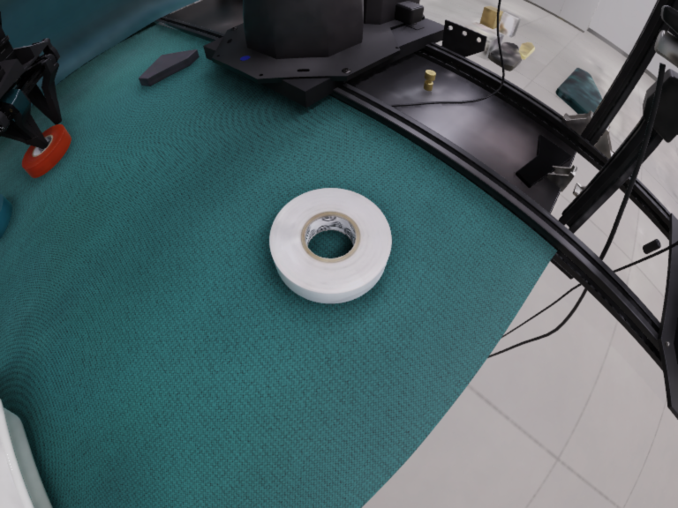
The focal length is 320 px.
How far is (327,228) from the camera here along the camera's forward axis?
217 millimetres

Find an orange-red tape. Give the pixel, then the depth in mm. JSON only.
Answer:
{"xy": [61, 141], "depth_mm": 254}

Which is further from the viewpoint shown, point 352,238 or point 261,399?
point 352,238

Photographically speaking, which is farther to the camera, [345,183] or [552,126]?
[552,126]

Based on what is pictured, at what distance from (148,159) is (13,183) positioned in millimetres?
246

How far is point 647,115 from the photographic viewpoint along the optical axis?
0.380 feet

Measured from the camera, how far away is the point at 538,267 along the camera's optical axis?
20.8 cm

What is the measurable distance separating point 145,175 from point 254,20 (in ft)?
0.602

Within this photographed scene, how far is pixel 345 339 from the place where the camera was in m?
0.185

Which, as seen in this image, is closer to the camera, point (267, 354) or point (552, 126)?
point (267, 354)

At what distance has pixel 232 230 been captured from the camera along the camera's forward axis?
0.218 m

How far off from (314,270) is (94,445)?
0.198m

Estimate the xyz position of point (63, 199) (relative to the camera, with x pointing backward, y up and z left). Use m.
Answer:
(-0.233, 0.055, 0.281)

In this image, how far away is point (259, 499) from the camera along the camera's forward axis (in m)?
0.138

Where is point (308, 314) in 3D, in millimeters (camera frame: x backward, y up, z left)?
(-192, -37, 19)

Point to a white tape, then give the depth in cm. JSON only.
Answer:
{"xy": [299, 219], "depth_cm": 20.1}

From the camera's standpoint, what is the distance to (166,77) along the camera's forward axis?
322 millimetres

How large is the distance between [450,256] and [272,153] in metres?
0.165

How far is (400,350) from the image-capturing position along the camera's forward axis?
18.2cm
